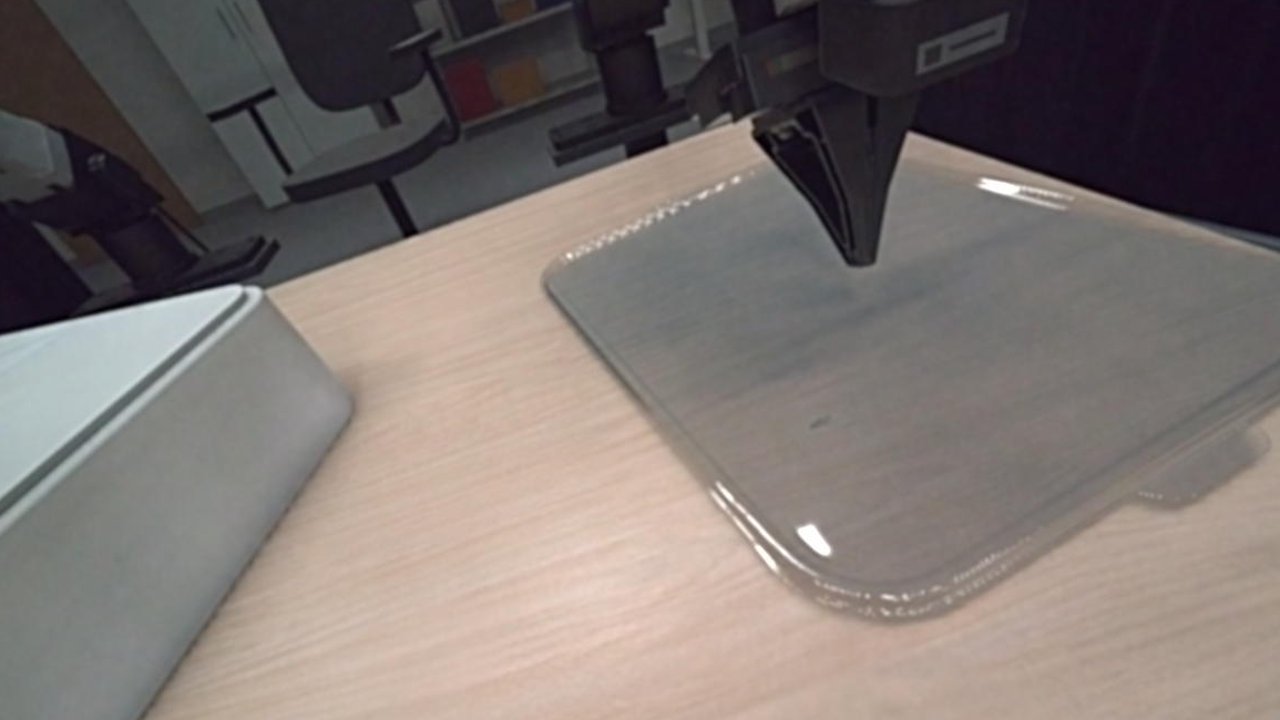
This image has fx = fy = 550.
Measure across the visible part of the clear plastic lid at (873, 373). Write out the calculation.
Physical span ≈ 23.7 cm
Endpoints: (681, 460), (1211, 223)
Span in pixels = √((1211 − 681)² + (460 − 223)²) = 581 px
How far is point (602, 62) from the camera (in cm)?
55.6
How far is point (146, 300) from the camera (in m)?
0.582
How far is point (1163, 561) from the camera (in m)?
0.146
